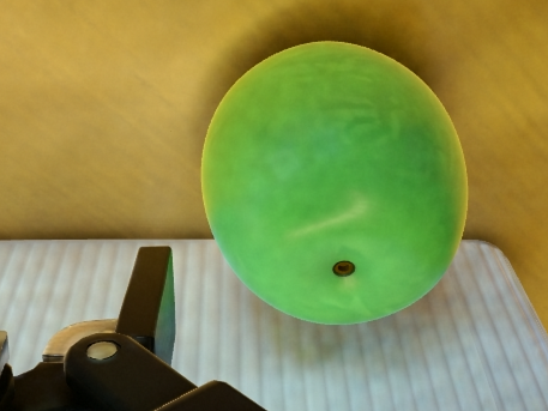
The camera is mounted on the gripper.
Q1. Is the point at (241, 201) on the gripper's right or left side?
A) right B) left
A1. B

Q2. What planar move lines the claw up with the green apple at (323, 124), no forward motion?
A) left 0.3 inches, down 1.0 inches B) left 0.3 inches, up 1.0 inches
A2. B

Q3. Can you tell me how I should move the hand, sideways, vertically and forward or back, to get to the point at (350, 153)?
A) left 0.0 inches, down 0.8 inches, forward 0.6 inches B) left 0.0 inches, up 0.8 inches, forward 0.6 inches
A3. B

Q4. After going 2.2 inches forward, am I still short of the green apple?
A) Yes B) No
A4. B

